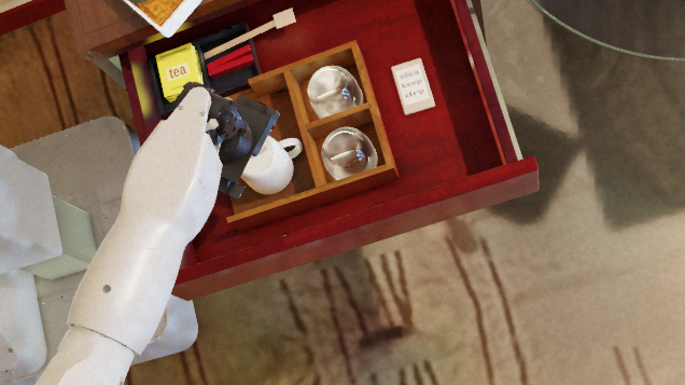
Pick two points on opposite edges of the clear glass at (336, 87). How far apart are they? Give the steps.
Physical size ≈ 7.3 cm
Edge pixels: (309, 97), (356, 81)
Apparent size = √((356 - 309)² + (97 - 81)²) = 50 px
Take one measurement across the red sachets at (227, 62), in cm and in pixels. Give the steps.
Physical size ≈ 7.5 cm
Edge pixels: (207, 70), (251, 54)
Apparent size = √((251 - 207)² + (70 - 54)²) = 47 px
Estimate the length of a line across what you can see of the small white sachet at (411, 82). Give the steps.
Physical size ≈ 7.9 cm
Edge pixels: (405, 62), (420, 110)
Apparent size = √((420 - 405)² + (110 - 62)²) = 50 px
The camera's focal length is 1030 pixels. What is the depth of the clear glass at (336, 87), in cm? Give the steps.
Depth = focal length × physical size / apparent size = 1030 × 7.3 / 50 = 150.4 cm
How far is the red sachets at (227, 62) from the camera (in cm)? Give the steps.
Depth = focal length × physical size / apparent size = 1030 × 7.5 / 47 = 164.4 cm
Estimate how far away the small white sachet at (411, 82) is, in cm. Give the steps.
Depth = focal length × physical size / apparent size = 1030 × 7.9 / 50 = 162.7 cm
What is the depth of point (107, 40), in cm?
150.3
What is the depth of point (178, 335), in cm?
214.6
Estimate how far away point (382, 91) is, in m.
1.567
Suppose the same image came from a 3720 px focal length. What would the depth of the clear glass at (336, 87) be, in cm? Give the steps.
Depth = focal length × physical size / apparent size = 3720 × 7.3 / 50 = 543.1 cm
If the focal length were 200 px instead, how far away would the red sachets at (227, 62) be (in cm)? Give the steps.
Depth = focal length × physical size / apparent size = 200 × 7.5 / 47 = 31.9 cm
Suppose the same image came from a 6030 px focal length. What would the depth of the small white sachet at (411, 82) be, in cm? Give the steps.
Depth = focal length × physical size / apparent size = 6030 × 7.9 / 50 = 952.7 cm
